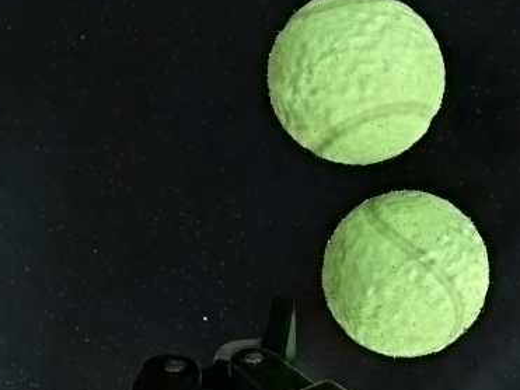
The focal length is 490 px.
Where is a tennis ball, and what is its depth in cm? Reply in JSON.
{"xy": [405, 254], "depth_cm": 16.4}
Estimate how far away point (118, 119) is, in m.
0.250
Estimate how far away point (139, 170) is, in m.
0.252
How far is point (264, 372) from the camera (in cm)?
10.3
